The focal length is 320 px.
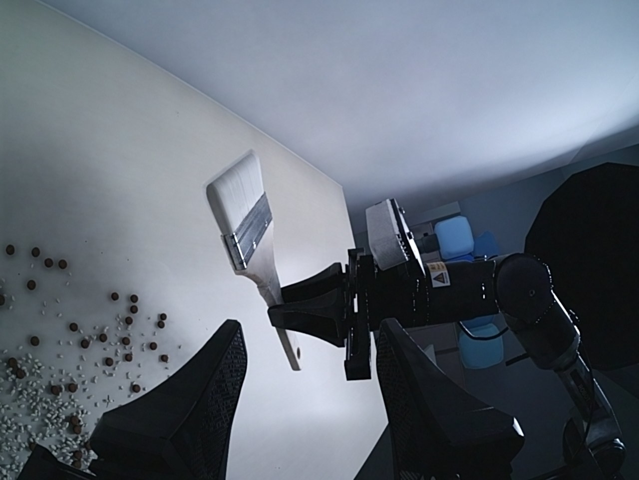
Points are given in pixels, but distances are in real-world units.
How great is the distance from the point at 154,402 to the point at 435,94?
0.629 m

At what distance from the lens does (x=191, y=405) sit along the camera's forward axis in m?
0.071

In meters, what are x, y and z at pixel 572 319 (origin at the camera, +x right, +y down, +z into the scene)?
(0.248, 0.078, 0.241)

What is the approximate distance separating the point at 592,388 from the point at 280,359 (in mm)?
399

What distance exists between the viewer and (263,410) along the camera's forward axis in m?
0.371

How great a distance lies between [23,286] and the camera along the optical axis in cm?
16.4

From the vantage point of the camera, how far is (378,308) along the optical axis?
0.264 metres

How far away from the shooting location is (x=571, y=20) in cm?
32.7

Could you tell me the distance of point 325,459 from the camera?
45.7 centimetres

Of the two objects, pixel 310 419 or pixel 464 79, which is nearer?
pixel 310 419

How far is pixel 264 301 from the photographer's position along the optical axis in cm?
44.6

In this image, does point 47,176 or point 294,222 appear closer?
point 47,176

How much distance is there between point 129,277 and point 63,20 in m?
0.294

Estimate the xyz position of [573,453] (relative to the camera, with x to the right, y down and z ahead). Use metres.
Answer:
(0.298, 0.250, 0.233)

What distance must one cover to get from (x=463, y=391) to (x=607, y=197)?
1425 mm

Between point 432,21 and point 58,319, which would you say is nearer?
point 58,319

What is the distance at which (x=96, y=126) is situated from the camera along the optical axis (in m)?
0.252
